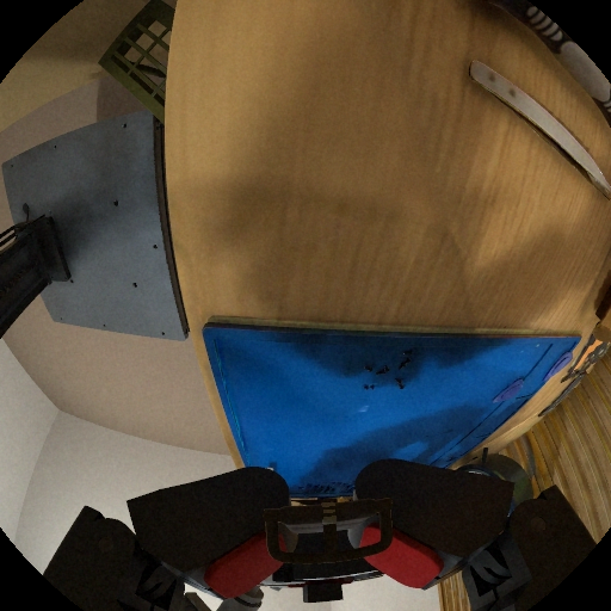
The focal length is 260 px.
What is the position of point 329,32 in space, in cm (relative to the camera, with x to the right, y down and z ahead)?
(0.6, -6.5, 3.7)

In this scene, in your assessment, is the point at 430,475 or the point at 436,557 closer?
the point at 436,557

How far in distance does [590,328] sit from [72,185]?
752 millimetres

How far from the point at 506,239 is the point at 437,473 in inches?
3.33

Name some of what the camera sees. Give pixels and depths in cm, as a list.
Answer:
- blue silicone repair mat (374, 377): 11.0 cm

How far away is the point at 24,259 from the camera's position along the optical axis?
33.8cm

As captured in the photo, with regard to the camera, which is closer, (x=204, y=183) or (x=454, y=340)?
(x=204, y=183)

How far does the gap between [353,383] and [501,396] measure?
113 millimetres

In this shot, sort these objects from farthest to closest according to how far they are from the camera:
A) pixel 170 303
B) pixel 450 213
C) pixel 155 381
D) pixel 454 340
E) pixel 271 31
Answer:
pixel 155 381 > pixel 170 303 > pixel 454 340 > pixel 450 213 > pixel 271 31

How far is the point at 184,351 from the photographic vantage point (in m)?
1.209

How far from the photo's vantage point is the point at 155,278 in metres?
0.478

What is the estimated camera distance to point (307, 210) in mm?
67

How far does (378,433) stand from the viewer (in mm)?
149

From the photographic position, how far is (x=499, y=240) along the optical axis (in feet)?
0.233

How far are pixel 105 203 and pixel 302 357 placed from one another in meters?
0.514

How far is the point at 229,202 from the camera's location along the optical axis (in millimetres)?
65

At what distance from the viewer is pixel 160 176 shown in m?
0.369

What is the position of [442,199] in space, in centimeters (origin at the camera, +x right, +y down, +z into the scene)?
(4.0, -3.1, 6.4)
